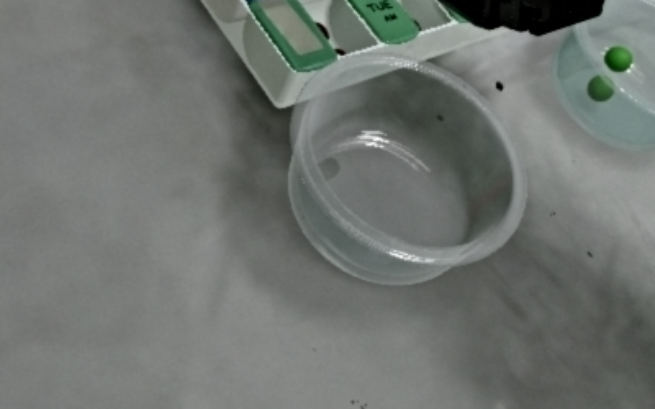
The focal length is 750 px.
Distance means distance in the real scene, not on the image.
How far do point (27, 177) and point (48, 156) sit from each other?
0.041 ft

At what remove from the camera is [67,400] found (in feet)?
0.859

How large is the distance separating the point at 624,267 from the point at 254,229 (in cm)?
19.0

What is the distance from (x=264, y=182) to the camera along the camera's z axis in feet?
1.080

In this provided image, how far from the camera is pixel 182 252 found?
299mm

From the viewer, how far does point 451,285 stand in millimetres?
334

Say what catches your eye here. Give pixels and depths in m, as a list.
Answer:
- translucent bowl [359, 177]: 0.341 m

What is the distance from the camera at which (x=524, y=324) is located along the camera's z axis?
1.099 ft

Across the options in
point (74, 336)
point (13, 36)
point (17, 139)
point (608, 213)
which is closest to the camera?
point (74, 336)

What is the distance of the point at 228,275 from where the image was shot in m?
0.302

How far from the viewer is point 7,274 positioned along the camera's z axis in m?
0.275

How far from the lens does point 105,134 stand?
0.318 metres

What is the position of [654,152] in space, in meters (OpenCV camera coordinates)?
(0.194, -0.030, 0.428)

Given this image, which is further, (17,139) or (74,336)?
(17,139)

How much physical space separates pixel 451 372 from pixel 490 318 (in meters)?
0.035

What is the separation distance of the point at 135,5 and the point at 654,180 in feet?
0.967

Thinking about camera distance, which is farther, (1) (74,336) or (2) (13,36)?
(2) (13,36)

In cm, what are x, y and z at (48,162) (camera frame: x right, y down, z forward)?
(-10.8, -1.7, 30.3)
